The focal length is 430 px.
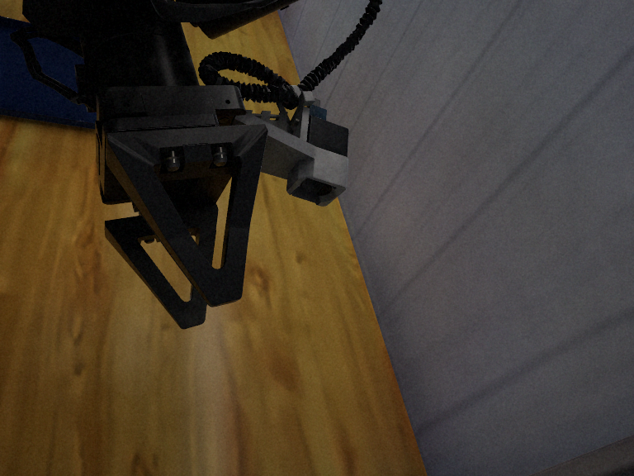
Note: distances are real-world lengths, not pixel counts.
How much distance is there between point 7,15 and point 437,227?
0.710 m

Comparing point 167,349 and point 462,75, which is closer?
point 167,349

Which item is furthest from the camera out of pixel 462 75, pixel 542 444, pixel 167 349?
pixel 462 75

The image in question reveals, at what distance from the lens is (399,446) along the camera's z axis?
1.428ft

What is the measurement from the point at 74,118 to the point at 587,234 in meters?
0.590

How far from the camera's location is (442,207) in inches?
17.89

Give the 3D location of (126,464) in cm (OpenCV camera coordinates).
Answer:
(-15.1, 17.9, 34.5)

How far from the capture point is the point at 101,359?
15.28 inches

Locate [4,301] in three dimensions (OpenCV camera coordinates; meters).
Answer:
(-0.281, 0.057, 0.391)

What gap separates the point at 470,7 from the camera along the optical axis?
448 mm

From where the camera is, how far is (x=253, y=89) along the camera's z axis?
237 millimetres

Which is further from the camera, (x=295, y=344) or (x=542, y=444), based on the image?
(x=295, y=344)

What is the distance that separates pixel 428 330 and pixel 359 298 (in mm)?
113

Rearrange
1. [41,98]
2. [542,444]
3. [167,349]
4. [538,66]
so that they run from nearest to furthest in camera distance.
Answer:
[542,444] → [538,66] → [167,349] → [41,98]

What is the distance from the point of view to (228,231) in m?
0.192

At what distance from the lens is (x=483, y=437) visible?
0.375m

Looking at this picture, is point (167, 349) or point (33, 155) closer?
point (167, 349)

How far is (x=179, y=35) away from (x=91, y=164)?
1.150 ft

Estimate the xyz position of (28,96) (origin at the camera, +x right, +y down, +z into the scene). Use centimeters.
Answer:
(-37.4, -18.3, 56.3)

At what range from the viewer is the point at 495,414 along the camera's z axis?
366 millimetres

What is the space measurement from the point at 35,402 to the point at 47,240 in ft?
0.550

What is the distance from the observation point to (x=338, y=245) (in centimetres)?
59.2

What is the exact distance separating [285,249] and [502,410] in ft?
0.987
